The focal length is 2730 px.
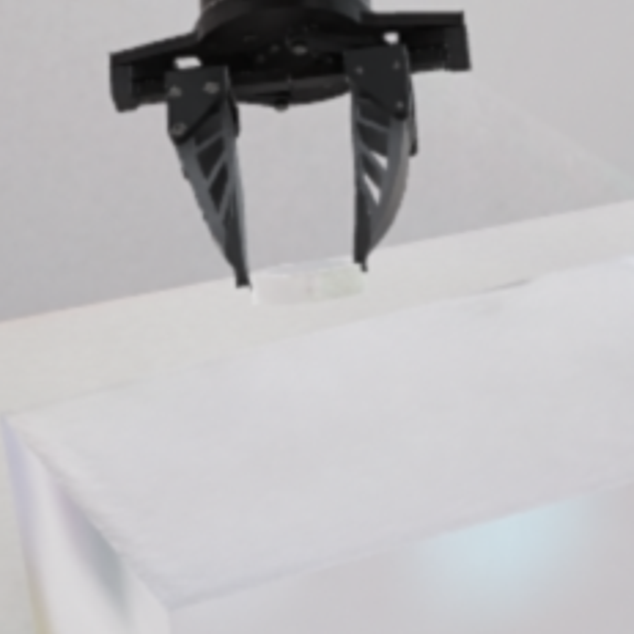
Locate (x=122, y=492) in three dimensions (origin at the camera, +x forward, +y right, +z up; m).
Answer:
(1.133, -0.081, -0.073)

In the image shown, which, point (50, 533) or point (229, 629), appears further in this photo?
point (50, 533)

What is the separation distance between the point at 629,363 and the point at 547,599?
158 mm

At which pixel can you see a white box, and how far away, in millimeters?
(459, 528), 1072 millimeters

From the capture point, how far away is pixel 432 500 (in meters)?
1.10

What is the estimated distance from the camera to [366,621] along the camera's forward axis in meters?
1.06

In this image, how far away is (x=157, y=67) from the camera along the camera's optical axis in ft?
3.68

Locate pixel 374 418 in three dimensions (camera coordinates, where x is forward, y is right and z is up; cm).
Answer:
(118.2, 2.5, -4.4)

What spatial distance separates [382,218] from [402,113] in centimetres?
4.2

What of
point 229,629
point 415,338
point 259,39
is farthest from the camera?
point 415,338

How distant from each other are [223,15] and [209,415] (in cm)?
19.6

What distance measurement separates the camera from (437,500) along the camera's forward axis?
1.10m

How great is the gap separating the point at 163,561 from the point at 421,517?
0.342 ft

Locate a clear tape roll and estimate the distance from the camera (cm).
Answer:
(275,278), 106.8 cm

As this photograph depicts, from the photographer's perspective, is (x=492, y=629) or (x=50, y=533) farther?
(x=50, y=533)

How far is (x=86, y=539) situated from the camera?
112.4 cm

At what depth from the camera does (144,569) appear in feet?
3.48

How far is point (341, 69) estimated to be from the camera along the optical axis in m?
1.12

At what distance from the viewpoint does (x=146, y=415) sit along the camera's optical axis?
1211 millimetres
